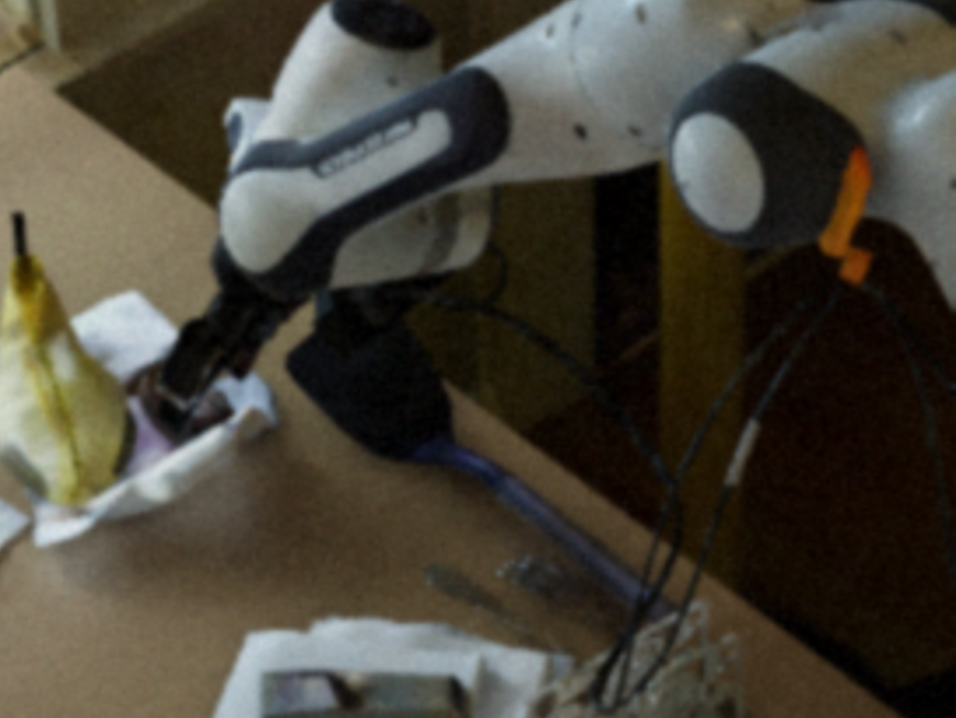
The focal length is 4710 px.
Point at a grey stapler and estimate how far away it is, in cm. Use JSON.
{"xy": [316, 702], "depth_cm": 292.8}
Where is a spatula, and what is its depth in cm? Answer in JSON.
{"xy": [400, 408], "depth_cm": 319.1}
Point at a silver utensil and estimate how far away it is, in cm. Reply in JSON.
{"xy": [565, 597], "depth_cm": 305.2}
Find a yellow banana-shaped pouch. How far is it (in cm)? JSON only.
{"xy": [57, 457], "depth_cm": 314.2}
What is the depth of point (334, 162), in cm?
283.6
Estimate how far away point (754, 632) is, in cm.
303.2
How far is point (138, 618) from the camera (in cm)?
308.8
